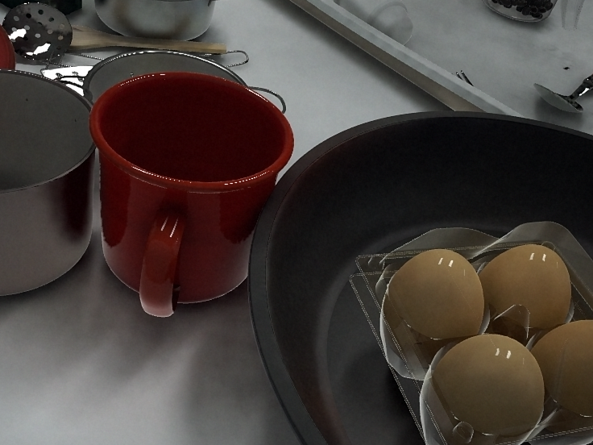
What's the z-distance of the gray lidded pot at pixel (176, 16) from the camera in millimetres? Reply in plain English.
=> The camera is 511 mm from the gray lidded pot at pixel (176, 16).
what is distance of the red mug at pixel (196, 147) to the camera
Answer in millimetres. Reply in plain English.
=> About 375 mm from the camera.
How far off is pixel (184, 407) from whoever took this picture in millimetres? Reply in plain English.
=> It's roughly 303 mm from the lens.
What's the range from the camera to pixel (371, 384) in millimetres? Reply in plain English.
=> About 324 mm.
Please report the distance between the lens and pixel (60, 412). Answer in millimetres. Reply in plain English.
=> Pixel (60, 412) sits about 290 mm away.
